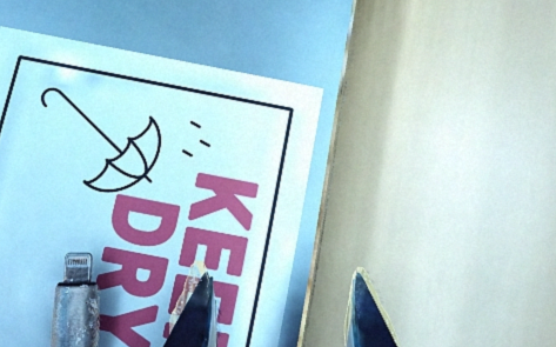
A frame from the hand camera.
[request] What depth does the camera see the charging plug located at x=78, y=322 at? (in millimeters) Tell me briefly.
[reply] Somewhere near 141 millimeters.
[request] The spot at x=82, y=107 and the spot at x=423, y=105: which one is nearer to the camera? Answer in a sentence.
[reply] The spot at x=82, y=107 is in front.
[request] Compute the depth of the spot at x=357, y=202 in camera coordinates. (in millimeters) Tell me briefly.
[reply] Estimated at 175 millimeters.
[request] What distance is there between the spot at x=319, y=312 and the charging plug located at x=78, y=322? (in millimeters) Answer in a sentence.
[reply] I get 67 millimeters.
